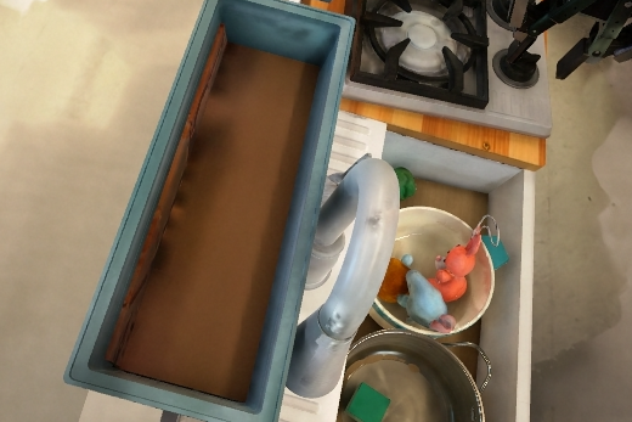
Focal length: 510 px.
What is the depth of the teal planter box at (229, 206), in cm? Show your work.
Real span ~ 10.1 cm
Endpoints: (136, 181), (315, 229)
Span in pixels = sqrt((315 - 136)**2 + (229 - 181)**2) = 185 px
Distance from the camera = focal length * real span / span in pixels = 510 * 10.1 / 185 = 27.8 cm
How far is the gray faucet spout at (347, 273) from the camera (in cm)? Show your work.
Real span ~ 12.6 cm
Endpoints: (323, 396), (370, 158)
Span in pixels = sqrt((370 - 323)**2 + (396 - 158)**2) = 243 px
Distance from the camera = focal length * real span / span in pixels = 510 * 12.6 / 243 = 26.4 cm
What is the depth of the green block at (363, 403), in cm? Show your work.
Real span ~ 3.0 cm
Endpoints: (352, 397), (383, 414)
Span in pixels = sqrt((383 - 352)**2 + (414 - 397)**2) = 35 px
Distance from the camera = focal length * real span / span in pixels = 510 * 3.0 / 35 = 43.7 cm
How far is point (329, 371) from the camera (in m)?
0.255
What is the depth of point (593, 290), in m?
1.078
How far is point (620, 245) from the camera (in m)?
1.128
